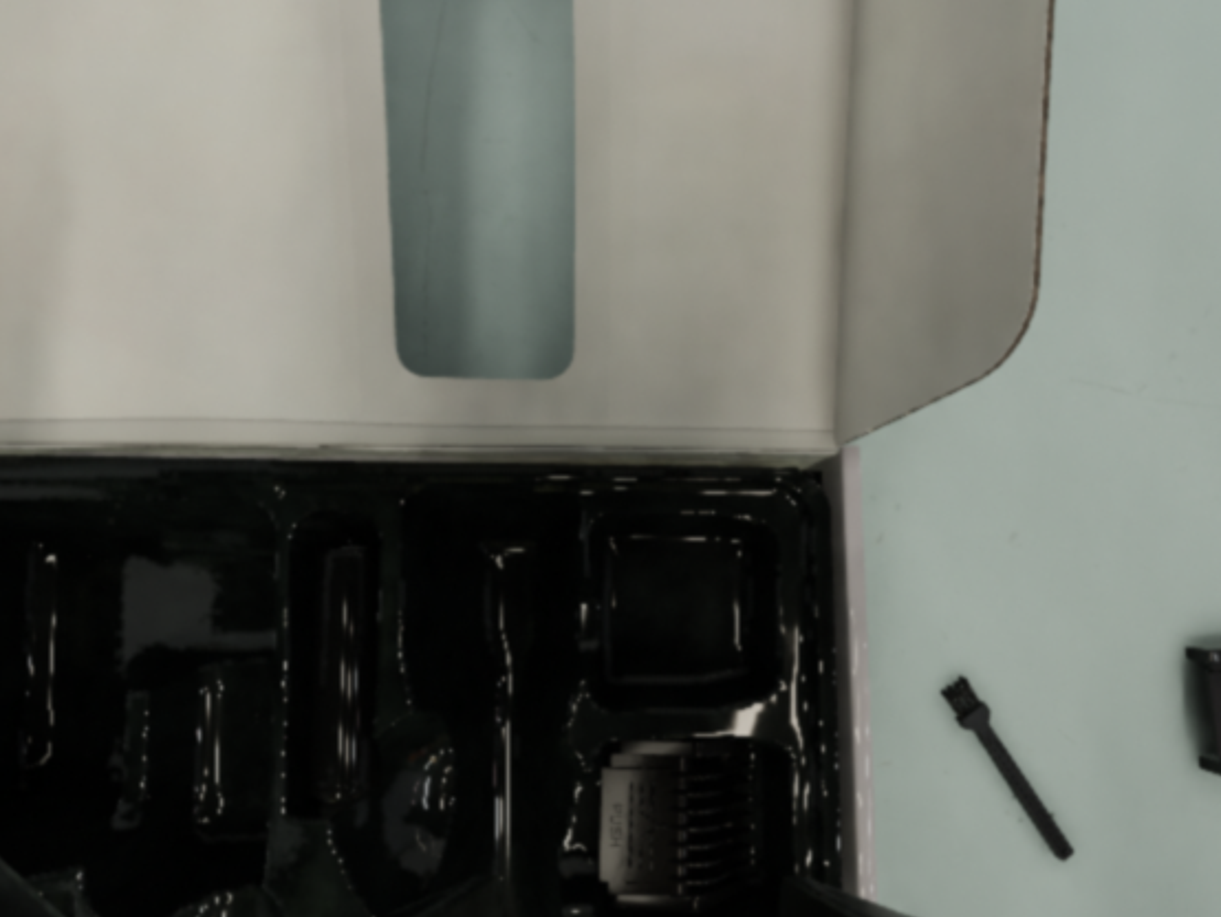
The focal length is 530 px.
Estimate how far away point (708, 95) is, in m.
0.133
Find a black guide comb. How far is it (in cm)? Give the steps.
Position in the image: (638, 812)
Edges: (601, 822), (724, 825)
Span in pixels = √((724 - 601)² + (825 - 822)²) = 123 px
Real span ≈ 3.5 cm
Depth = focal length · real span / span in pixels = 530 · 3.5 / 123 = 15.1 cm
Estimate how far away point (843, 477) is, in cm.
14.4
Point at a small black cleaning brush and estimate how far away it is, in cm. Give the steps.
Position in the image: (1010, 770)
Edges: (951, 685), (1073, 852)
Span in pixels = √((1073 - 951)² + (852 - 685)²) = 207 px
Real span ≈ 7.9 cm
Depth = focal length · real span / span in pixels = 530 · 7.9 / 207 = 20.2 cm
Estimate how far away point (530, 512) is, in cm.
16.7
